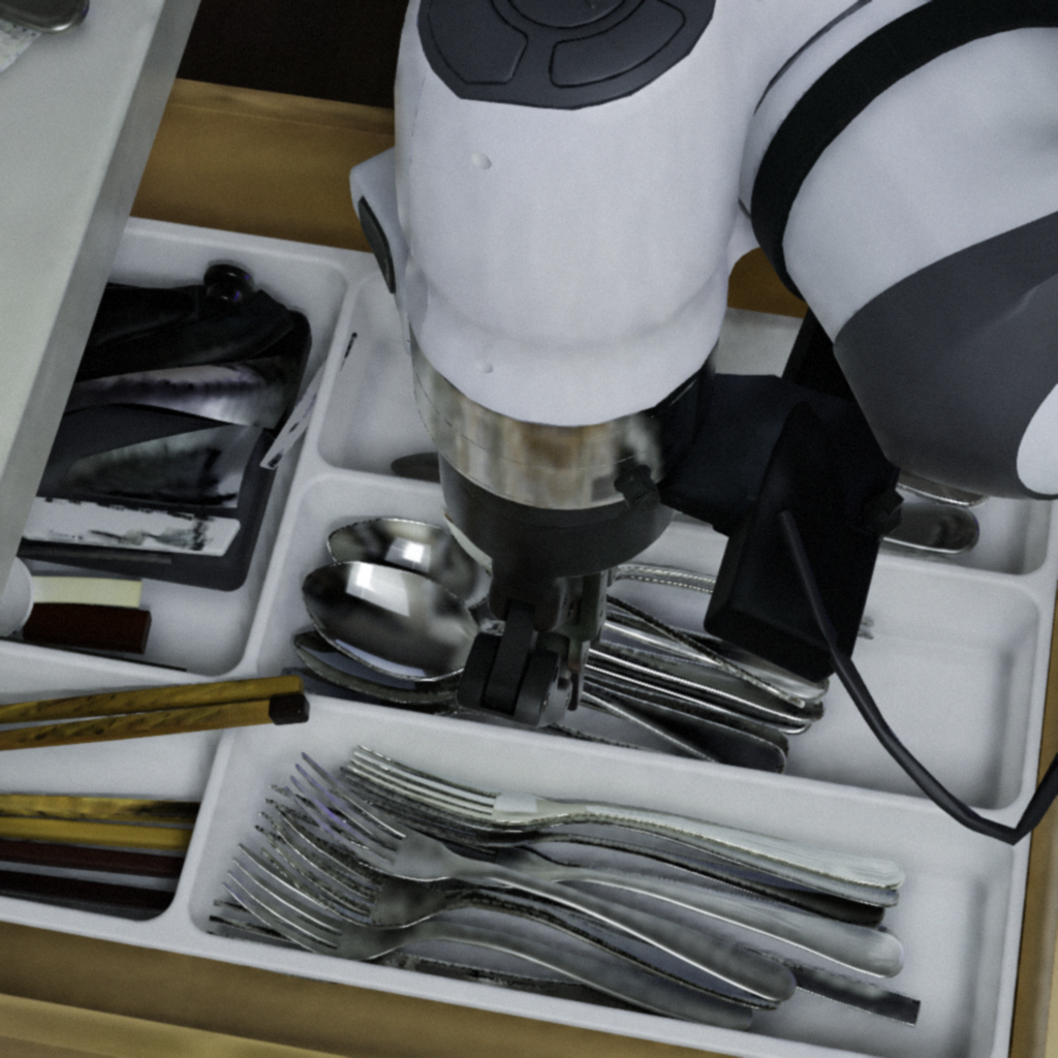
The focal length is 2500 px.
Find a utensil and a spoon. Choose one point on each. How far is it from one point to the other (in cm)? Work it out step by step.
Utensil: pixel (719, 963), depth ≈ 84.7 cm
Spoon: pixel (396, 639), depth ≈ 90.4 cm
Difference across the image ≈ 15.6 cm
Depth difference = 90.4 − 84.7 = 5.7 cm
Distance = √(difference across the image² + depth difference²) = √(15.6² + 5.7²) = 16.6 cm
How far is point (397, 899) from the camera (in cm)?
86.6
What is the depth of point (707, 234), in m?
0.616
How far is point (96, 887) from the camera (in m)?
0.870
